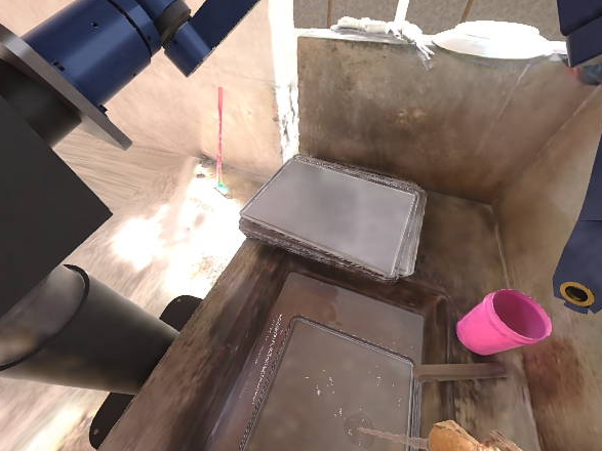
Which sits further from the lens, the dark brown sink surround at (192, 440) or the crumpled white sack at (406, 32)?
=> the crumpled white sack
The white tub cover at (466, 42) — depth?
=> 47.6 centimetres
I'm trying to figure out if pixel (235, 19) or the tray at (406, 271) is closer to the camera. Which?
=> pixel (235, 19)
